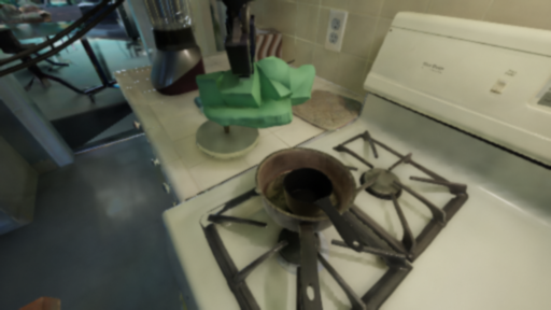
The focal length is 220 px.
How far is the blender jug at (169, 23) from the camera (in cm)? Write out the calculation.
True span ≈ 11.3 cm
Opposite edges: (151, 27), (190, 19)
Apparent span = √((190 - 151)² + (27 - 19)²) = 40 px
Depth = focal length × true span / apparent span = 220 × 11.3 / 40 = 62.1 cm
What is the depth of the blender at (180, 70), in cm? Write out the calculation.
True span ≈ 17.0 cm
Opposite edges: (150, 73), (204, 68)
Apparent span = √((204 - 150)² + (73 - 68)²) = 54 px
Depth = focal length × true span / apparent span = 220 × 17.0 / 54 = 69.3 cm
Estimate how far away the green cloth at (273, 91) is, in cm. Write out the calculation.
True span ≈ 17.8 cm
Opposite edges: (203, 108), (313, 82)
Apparent span = √((313 - 203)² + (108 - 82)²) = 113 px
Depth = focal length × true span / apparent span = 220 × 17.8 / 113 = 34.7 cm
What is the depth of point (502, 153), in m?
0.41
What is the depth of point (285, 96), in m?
0.33
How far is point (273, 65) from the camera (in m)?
0.32
